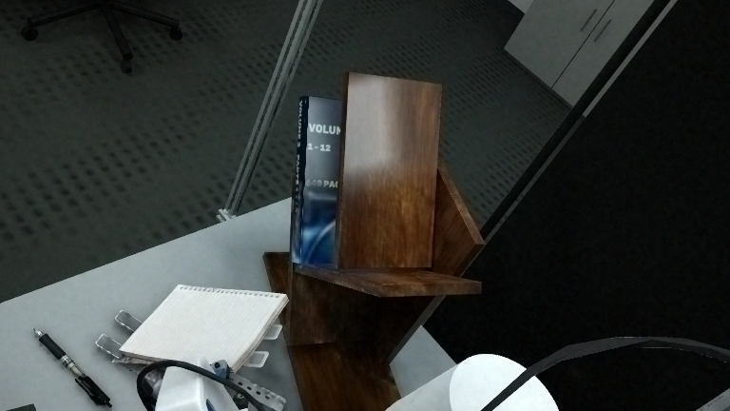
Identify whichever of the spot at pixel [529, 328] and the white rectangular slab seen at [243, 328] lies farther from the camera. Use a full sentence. Of the spot at pixel [529, 328] and the white rectangular slab seen at [243, 328], the one farther from the camera is the spot at pixel [529, 328].
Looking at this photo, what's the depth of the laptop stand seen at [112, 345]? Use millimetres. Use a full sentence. The depth at the laptop stand seen at [112, 345] is 860 mm.
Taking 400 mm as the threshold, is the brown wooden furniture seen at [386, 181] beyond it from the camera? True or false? True.
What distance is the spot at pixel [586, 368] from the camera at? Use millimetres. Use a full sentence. The depth of the spot at pixel [586, 368] is 1107 mm.
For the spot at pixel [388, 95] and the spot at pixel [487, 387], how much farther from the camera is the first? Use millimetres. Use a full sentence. The spot at pixel [388, 95] is farther from the camera than the spot at pixel [487, 387] by 151 mm.
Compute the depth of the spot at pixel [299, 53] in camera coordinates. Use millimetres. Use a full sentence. The spot at pixel [299, 53] is at a depth of 1114 mm.
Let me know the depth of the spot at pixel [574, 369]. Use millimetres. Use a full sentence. The estimated depth of the spot at pixel [574, 369] from the camera is 1123 mm.
